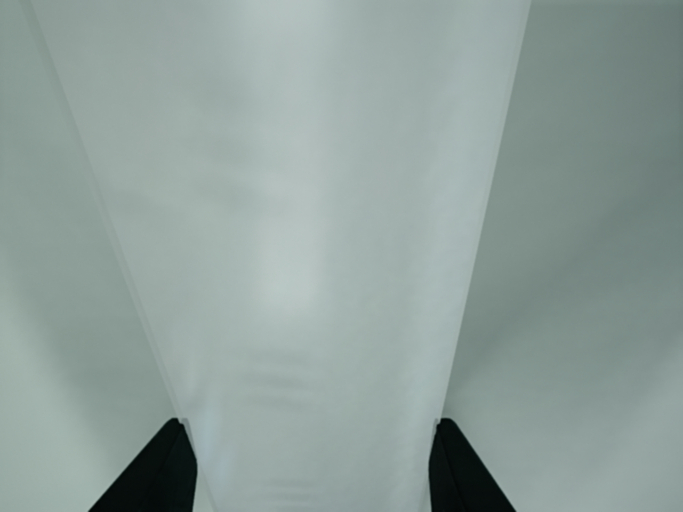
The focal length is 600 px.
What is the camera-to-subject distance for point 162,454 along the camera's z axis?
9.1cm

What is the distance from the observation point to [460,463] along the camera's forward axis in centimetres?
8.9

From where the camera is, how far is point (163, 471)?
89 millimetres

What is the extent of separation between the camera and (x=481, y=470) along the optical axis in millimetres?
87

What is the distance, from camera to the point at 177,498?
0.317 ft

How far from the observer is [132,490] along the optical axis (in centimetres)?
8.2

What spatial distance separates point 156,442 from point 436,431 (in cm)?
4.6

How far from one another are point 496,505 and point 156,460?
49mm

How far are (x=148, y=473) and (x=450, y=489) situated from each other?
1.72 inches

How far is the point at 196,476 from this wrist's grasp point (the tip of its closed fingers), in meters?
0.022

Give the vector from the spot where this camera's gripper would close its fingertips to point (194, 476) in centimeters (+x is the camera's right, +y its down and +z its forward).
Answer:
(-2.1, 0.7, 0.1)

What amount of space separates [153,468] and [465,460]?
4.6 cm

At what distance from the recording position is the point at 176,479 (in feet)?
0.315

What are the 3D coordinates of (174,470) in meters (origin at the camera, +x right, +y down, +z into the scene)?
(-0.026, 0.034, 0.095)

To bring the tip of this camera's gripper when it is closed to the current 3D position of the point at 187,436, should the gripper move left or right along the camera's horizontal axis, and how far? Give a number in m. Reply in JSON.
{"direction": "left", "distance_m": 0.021}

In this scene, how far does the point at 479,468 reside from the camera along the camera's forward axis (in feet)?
0.287

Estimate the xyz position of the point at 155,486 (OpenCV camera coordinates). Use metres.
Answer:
(-0.026, 0.033, 0.085)

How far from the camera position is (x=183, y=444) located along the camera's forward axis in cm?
10.0

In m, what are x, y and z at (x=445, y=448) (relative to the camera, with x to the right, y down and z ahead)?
(0.016, 0.030, 0.093)

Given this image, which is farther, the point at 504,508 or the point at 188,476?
the point at 188,476
